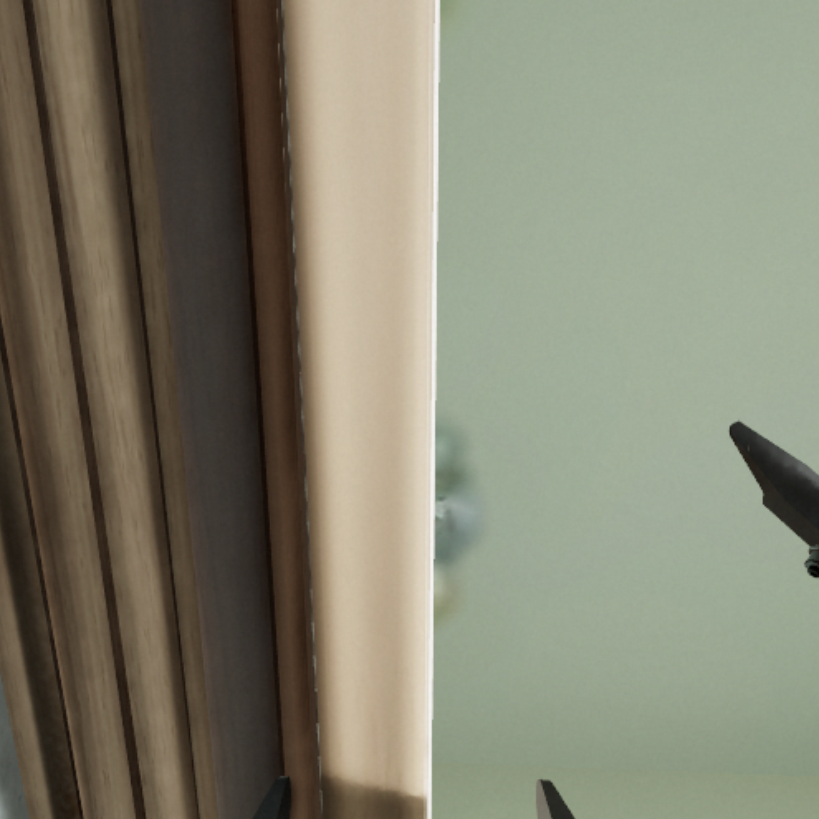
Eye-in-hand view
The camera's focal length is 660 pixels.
Prompt: How distant is the surface at <73, 255> from the gripper fingertips? Answer in centimeters. Number only.
Response: 11.6

Prompt: Camera view: the surface at <209, 348> left or right of the gripper?
Response: left

Prompt: In the direction the gripper is pointing, how far off is the surface at <209, 348>? Answer in centimeters. Number only.
Response: 2.8

